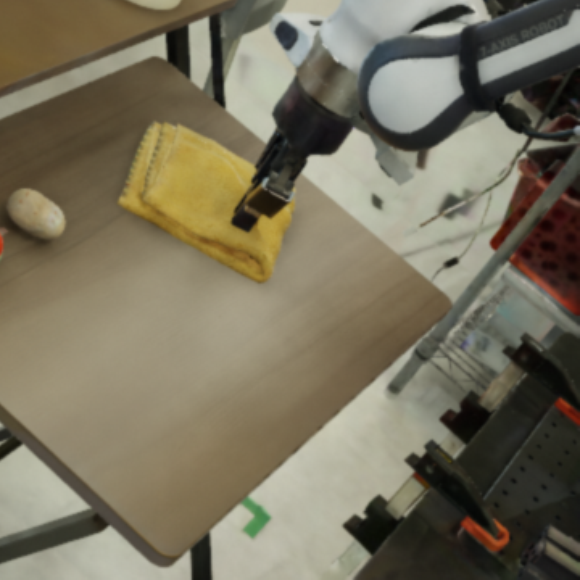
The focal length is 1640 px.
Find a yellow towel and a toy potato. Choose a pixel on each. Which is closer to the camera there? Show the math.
Yellow towel: at (195, 186), depth ~ 170.3 cm
Toy potato: at (49, 216), depth ~ 151.9 cm
Compare the depths: 151.9 < 170.3
Answer: toy potato
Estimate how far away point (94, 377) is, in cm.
143.3
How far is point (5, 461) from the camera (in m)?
2.349
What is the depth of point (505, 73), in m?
1.343
